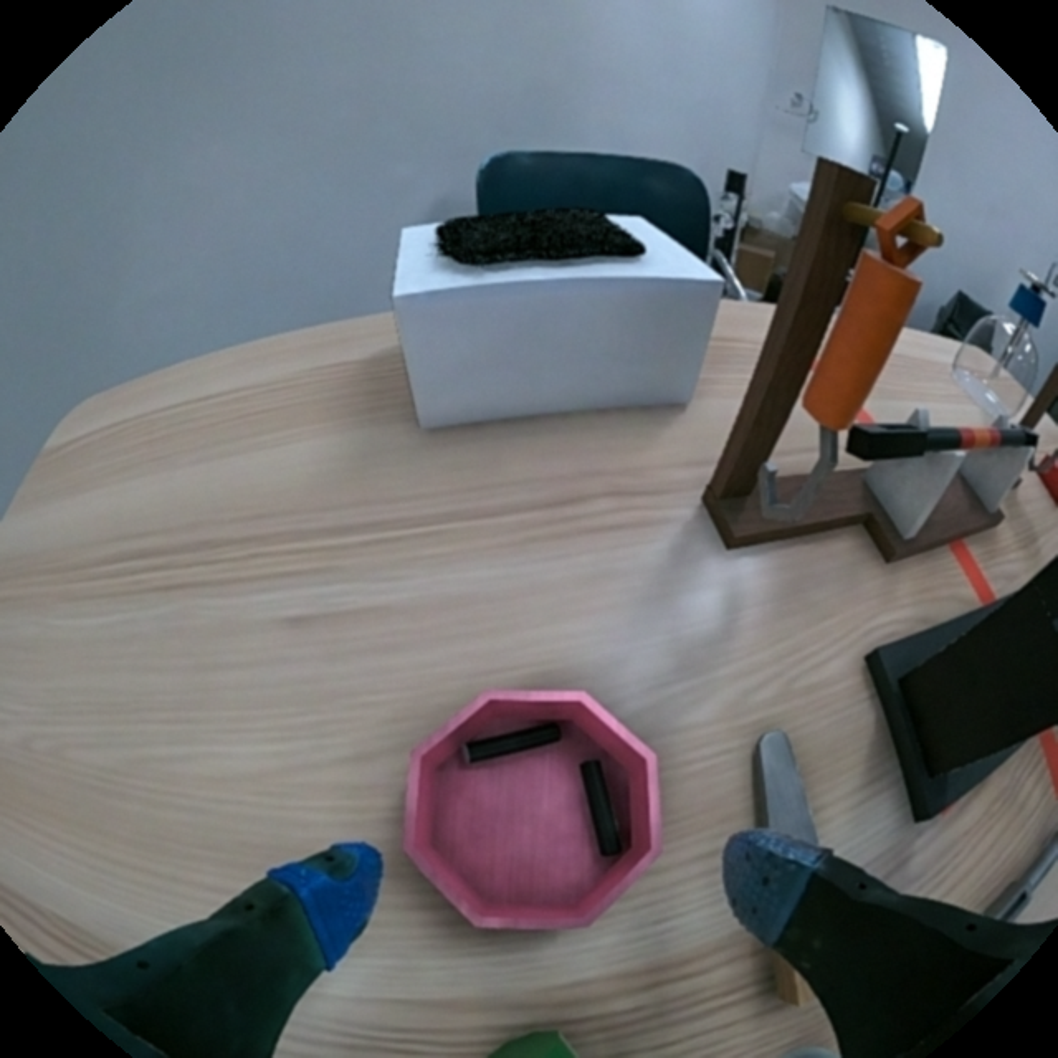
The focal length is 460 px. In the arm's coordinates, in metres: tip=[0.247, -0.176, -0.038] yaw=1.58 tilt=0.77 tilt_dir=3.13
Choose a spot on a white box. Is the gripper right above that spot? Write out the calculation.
White box: at (551, 316)
Spot straight below the gripper: (549, 844)
Error right in the image: about 0.004 m
Error up in the image: about 0.194 m
Image right, in the arm's axes = (cos(yaw), sin(yaw)) = (cos(1.58), sin(1.58)) = (-0.009, 1.000)
Image up, in the arm's axes = (-sin(yaw), cos(yaw)) = (-1.000, -0.009)
Move = error right * image right + error up * image up = 0.004 * (-0.009, 1.000) + 0.194 * (-1.000, -0.009) = (-0.194, 0.002) m
Target = tip + move = (0.247, -0.176) + (-0.194, 0.002) = (0.053, -0.174) m
Distance to move = sqrt((-0.194)^2 + 0.002^2) = 0.194 m
Lined up (within 0.02 m)? 0.194 >= 0.02, so no
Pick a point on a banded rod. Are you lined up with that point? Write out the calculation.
Banded rod: at (868, 437)
Spot straight below the gripper: (549, 844)
Error right in the image: about 0.121 m
Error up in the image: about 0.114 m
Image right, in the arm's axes = (cos(yaw), sin(yaw)) = (cos(1.58), sin(1.58)) = (-0.009, 1.000)
Image up, in the arm's axes = (-sin(yaw), cos(yaw)) = (-1.000, -0.009)
Move = error right * image right + error up * image up = 0.121 * (-0.009, 1.000) + 0.114 * (-1.000, -0.009) = (-0.115, 0.120) m
Target = tip + move = (0.247, -0.176) + (-0.115, 0.120) = (0.132, -0.056) m
Distance to move = sqrt((-0.115)^2 + 0.120^2) = 0.166 m
Lined up (within 0.02 m)? 0.166 >= 0.02, so no
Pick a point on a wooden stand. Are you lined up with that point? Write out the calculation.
Wooden stand: at (824, 250)
Spot straight below the gripper: (549, 844)
Error right in the image: about 0.079 m
Error up in the image: about 0.129 m
Image right, in the arm's axes = (cos(yaw), sin(yaw)) = (cos(1.58), sin(1.58)) = (-0.009, 1.000)
Image up, in the arm's axes = (-sin(yaw), cos(yaw)) = (-1.000, -0.009)
Move = error right * image right + error up * image up = 0.079 * (-0.009, 1.000) + 0.129 * (-1.000, -0.009) = (-0.130, 0.078) m
Target = tip + move = (0.247, -0.176) + (-0.130, 0.078) = (0.117, -0.098) m
Distance to move = sqrt((-0.130)^2 + 0.078^2) = 0.152 m
Lined up (within 0.02 m)? 0.152 >= 0.02, so no
